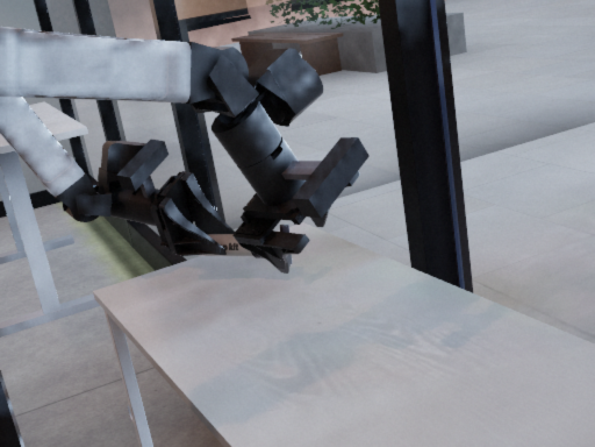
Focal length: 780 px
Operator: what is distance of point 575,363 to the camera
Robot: ~82.8 centimetres.
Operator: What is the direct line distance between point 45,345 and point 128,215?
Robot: ~191.2 centimetres.
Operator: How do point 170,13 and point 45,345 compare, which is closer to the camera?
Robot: Point 170,13.
